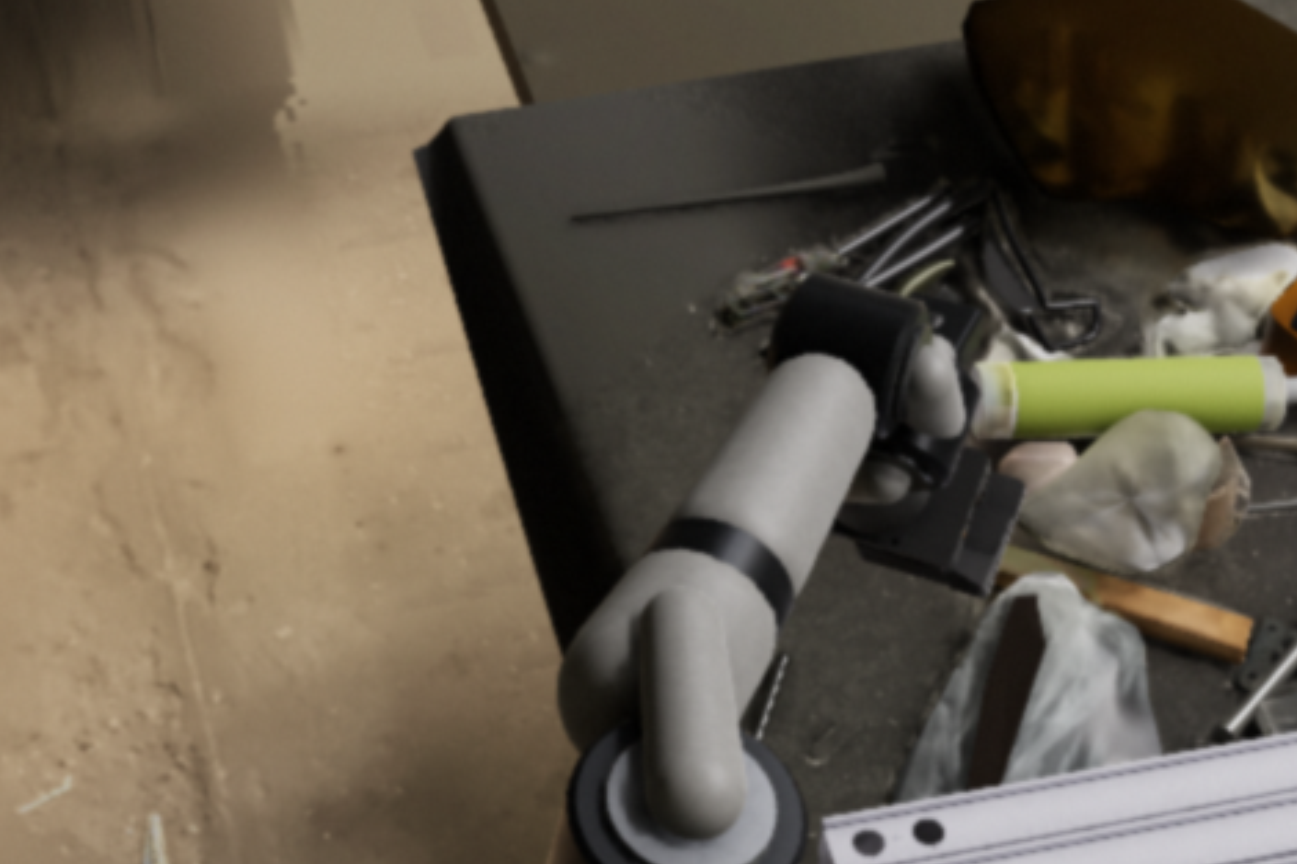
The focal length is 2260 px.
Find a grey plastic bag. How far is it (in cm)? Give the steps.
Location: (1132, 531)
Edges: (1068, 466), (1203, 511)
Apparent size = sqrt((1203 - 1068)^2 + (511 - 466)^2) = 142 px
Actual size: about 8.9 cm
Distance from the camera = focal length * actual size / apparent size = 2260 * 8.9 / 142 = 141.6 cm
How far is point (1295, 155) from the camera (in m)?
1.616
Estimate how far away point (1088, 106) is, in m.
1.652
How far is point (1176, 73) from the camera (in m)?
1.683
